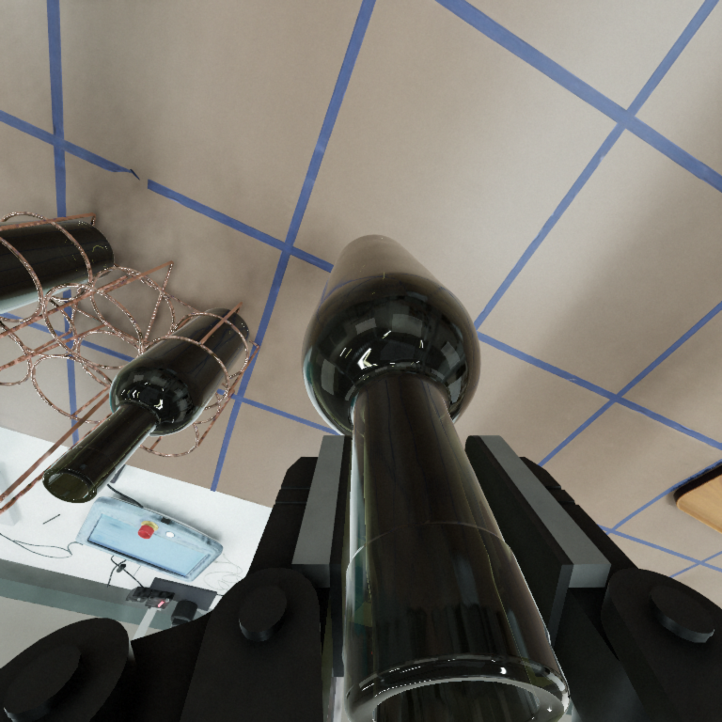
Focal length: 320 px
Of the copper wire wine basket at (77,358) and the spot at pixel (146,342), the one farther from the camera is the spot at pixel (146,342).
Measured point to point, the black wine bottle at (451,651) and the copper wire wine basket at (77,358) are 40 cm apart.
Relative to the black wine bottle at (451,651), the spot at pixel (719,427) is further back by 43 cm.
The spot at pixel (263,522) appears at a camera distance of 78 cm.
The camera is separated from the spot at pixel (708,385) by 43 cm.
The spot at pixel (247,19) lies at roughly 26 cm from the camera.
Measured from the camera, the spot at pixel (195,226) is 35 cm away.
